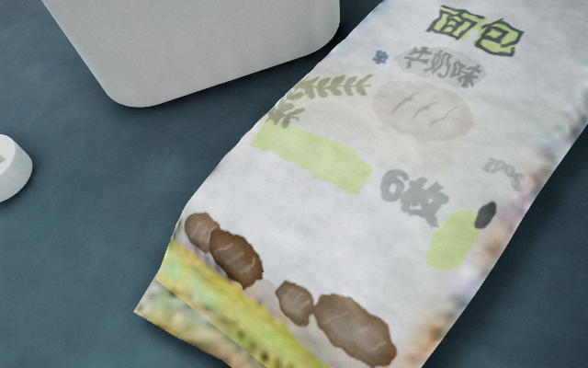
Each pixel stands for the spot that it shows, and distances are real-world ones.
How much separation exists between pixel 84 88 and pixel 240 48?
0.297 feet

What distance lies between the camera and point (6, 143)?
23.1 centimetres

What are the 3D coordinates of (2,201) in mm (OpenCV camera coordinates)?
(-132, 8, 230)

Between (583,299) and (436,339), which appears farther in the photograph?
(583,299)

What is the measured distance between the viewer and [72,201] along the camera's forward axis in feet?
0.740

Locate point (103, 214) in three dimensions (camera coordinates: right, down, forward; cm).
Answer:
(-8.2, 1.3, 21.9)

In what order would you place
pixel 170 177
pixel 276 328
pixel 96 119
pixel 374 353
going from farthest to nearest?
1. pixel 96 119
2. pixel 170 177
3. pixel 276 328
4. pixel 374 353

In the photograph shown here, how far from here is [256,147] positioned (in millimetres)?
182

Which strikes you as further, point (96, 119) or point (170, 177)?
point (96, 119)

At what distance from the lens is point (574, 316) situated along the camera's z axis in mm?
169

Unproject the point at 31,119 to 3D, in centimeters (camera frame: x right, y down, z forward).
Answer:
(-13.4, -3.3, 25.9)

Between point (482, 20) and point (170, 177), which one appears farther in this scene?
point (170, 177)

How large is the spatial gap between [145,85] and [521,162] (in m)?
0.165

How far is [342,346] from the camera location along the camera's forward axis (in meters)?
0.146

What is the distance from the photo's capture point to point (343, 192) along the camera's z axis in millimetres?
164

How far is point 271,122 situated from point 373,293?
0.076 m

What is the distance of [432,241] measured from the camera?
0.500 ft

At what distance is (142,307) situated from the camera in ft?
0.602

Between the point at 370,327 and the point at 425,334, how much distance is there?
16mm

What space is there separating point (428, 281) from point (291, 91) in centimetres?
9.2

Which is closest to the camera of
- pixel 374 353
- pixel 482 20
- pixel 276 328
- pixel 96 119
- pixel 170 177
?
pixel 374 353

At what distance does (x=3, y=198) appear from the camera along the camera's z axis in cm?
22.9

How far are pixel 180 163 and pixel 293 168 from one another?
75 mm
